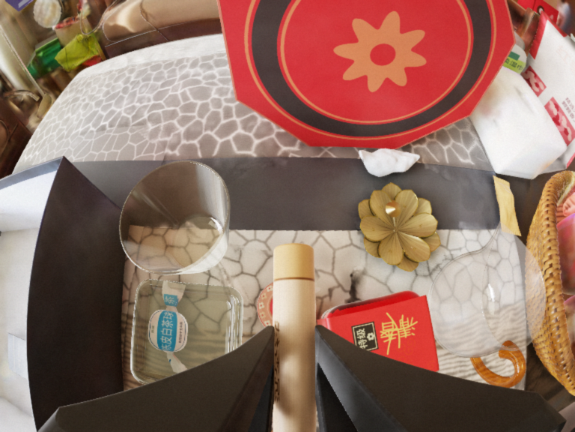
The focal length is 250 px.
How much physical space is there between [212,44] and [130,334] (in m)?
0.496

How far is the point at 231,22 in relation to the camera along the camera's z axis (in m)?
0.147

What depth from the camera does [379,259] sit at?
0.231 m

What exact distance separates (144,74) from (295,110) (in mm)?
349

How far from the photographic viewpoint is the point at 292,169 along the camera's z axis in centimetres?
27.4

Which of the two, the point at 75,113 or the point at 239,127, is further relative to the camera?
the point at 75,113

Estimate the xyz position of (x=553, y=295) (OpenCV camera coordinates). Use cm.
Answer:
(25.0, 7.4, 13.4)

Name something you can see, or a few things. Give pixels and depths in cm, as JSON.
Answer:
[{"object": "gold foil packet", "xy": [502, 197], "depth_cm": 24.4}, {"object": "clear cup", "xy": [193, 212], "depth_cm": 23.9}, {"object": "blue white wrapped sweet", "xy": [171, 327], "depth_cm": 17.8}, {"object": "white package", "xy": [529, 130], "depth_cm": 19.6}, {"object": "clear glass pitcher", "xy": [488, 301], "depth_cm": 19.9}]

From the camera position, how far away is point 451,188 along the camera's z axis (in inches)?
10.43

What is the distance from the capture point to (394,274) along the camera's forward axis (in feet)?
0.738

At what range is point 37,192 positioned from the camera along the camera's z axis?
17.1 centimetres

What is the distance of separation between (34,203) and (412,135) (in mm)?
449

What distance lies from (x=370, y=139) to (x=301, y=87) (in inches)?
4.27

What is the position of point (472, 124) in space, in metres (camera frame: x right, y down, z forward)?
(0.298, -0.147, 0.316)

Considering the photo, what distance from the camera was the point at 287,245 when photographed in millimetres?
87

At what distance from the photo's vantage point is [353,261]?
23.1 centimetres

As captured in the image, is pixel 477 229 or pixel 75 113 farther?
pixel 75 113
